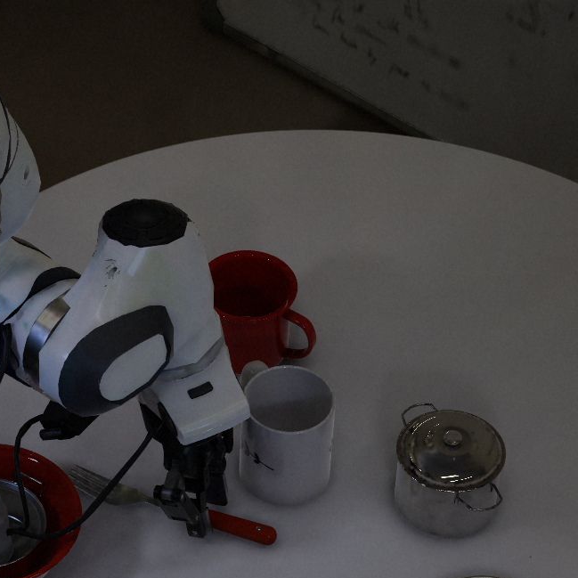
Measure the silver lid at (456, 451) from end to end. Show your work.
Real size ≈ 9.6 cm
Endpoints: (396, 451), (505, 451)
Size in the image = 505 − 396 = 109 px
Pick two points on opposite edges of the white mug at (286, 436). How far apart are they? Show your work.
Real size ≈ 12.5 cm
Endpoints: (286, 505), (288, 365)
Size in the image = √((288 − 286)² + (505 − 365)²) = 140 px
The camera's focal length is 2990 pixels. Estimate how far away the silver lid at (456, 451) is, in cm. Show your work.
Distance from the camera = focal length × real size / size in the image = 2990 × 9.6 / 109 = 263.3 cm
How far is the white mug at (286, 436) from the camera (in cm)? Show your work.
Distance from the camera = focal length × real size / size in the image = 2990 × 12.5 / 140 = 267.0 cm
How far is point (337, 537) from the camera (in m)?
2.638
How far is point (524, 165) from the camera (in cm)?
295.4
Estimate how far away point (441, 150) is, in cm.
296.8
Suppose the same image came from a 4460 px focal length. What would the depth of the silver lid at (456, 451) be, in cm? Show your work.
Distance from the camera = focal length × real size / size in the image = 4460 × 9.6 / 109 = 392.8 cm
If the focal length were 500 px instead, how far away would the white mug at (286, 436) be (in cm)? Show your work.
Distance from the camera = focal length × real size / size in the image = 500 × 12.5 / 140 = 44.6 cm
